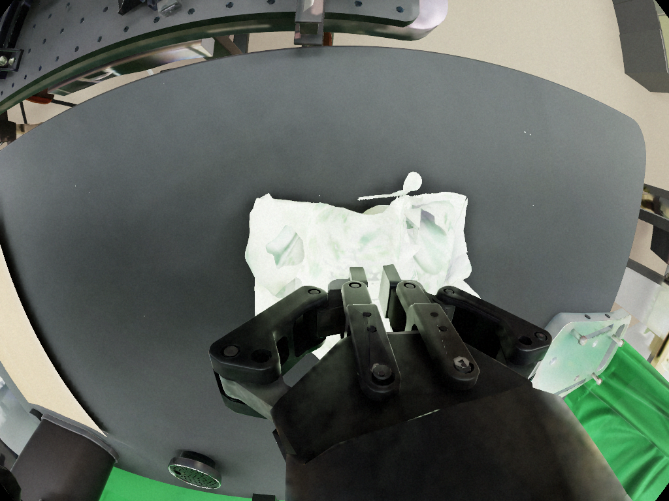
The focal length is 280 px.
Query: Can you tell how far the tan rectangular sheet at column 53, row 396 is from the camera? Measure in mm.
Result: 285
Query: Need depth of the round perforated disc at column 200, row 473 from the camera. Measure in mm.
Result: 296
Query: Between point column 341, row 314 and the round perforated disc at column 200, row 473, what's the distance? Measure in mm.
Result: 413
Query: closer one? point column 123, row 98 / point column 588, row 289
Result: point column 123, row 98
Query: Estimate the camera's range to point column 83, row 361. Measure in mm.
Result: 250
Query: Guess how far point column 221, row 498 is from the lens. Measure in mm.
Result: 453
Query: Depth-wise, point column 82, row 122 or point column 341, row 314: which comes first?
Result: point column 341, row 314
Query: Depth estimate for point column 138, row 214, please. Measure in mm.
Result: 191
